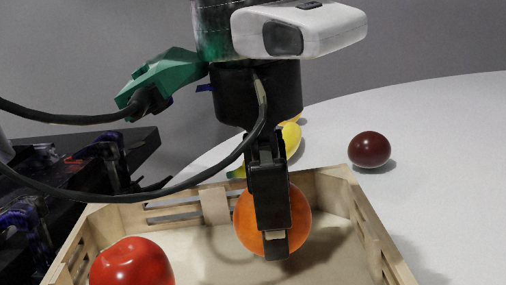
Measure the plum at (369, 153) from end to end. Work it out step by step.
Real size ≈ 4.7 cm
Edge pixels: (369, 130), (369, 167)
Size in pixels = 167 − 130 = 37 px
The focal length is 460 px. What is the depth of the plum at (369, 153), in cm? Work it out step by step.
Distance = focal length × real size / size in pixels = 460 × 4.7 / 37 = 58.4 cm
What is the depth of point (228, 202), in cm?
52.5
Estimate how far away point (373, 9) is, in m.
1.326
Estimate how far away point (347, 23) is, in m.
0.304
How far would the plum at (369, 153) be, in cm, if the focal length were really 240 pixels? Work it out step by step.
Distance = focal length × real size / size in pixels = 240 × 4.7 / 37 = 30.5 cm
